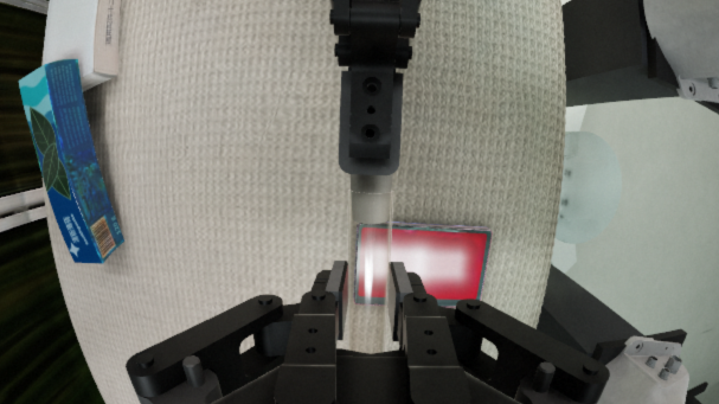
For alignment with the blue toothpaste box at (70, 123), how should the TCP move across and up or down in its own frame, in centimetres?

28.2 centimeters to the left, then 10.2 centimeters up.

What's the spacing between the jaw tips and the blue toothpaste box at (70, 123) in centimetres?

31.3 centimeters.

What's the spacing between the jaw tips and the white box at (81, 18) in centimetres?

38.3 centimeters.

